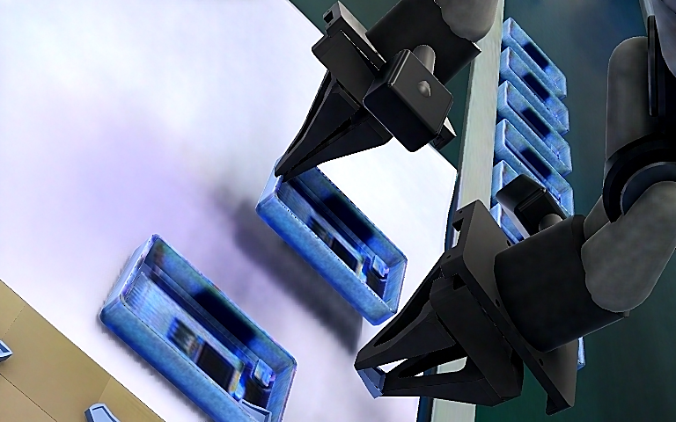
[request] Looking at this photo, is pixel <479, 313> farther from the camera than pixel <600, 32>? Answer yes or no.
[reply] no
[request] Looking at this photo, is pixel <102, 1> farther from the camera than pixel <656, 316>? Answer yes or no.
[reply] no
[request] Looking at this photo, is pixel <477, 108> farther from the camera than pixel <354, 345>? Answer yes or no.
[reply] yes
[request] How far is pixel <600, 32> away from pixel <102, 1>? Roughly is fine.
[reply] roughly 141 cm
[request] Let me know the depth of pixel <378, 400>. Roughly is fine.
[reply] roughly 79 cm
